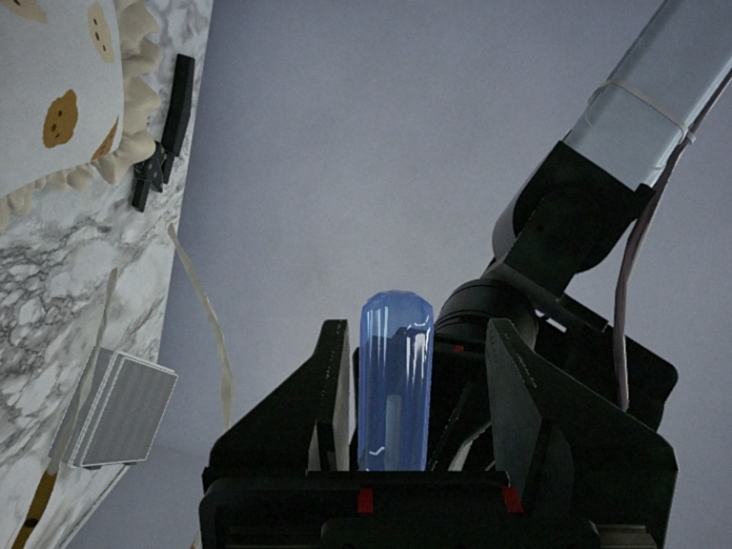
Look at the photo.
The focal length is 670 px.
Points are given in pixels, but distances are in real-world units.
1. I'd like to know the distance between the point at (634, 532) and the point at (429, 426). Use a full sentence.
The actual distance between the point at (634, 532) and the point at (429, 426) is close to 0.164 m.
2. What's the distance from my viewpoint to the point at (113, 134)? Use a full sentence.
The scene depth at the point at (113, 134) is 0.482 m.
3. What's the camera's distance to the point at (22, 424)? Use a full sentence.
The z-distance from the camera to the point at (22, 424) is 0.599 m.
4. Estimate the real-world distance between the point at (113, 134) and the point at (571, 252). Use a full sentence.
The straight-line distance between the point at (113, 134) and the point at (571, 252) is 0.330 m.
